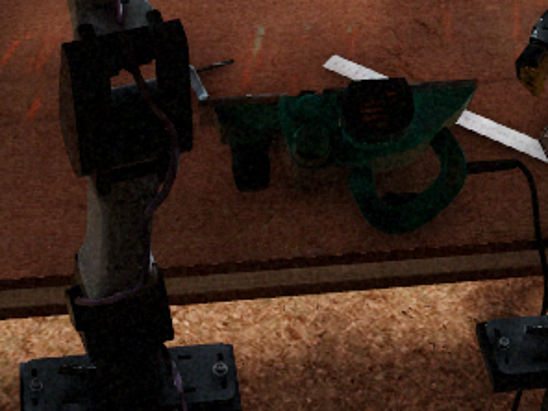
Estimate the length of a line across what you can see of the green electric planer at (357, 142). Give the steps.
Actual size ≈ 15.5 cm
Edges: (350, 83), (367, 222)
Apparent size = sqrt((367 - 350)^2 + (222 - 83)^2) = 140 px
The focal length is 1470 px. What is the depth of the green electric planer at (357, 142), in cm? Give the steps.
Distance = focal length * actual size / apparent size = 1470 * 15.5 / 140 = 162.8 cm
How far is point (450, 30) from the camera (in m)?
1.85
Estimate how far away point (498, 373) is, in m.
1.44
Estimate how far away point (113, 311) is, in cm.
131.5
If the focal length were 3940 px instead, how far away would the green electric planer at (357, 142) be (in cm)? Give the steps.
Distance = focal length * actual size / apparent size = 3940 * 15.5 / 140 = 436.2 cm
